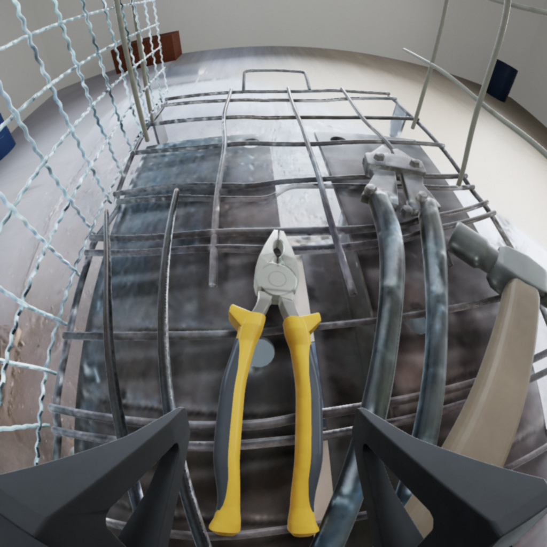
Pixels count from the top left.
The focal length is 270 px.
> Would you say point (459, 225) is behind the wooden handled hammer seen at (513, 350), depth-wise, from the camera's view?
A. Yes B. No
A. Yes
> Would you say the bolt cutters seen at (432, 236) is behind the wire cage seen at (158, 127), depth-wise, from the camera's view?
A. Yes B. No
B. No
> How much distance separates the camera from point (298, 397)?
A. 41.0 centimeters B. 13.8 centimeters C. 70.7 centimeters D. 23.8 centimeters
B. 13.8 centimeters
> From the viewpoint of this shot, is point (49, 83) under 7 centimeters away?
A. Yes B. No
B. No
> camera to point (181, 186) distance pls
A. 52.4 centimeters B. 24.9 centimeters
B. 24.9 centimeters
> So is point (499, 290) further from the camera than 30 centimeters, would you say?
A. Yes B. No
B. No
